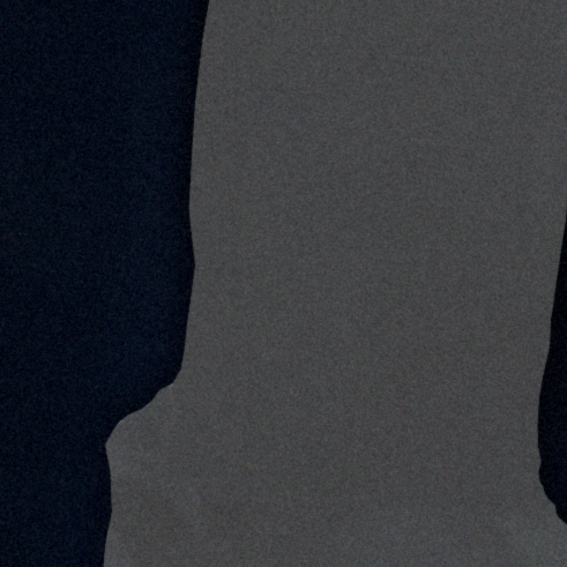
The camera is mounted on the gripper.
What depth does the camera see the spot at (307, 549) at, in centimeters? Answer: 10.7 cm.
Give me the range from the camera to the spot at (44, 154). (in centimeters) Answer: 9.4 cm.
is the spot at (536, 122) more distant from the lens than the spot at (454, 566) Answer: No.
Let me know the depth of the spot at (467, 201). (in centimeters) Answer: 8.8 cm.
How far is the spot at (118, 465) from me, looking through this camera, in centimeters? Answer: 9.9 cm.
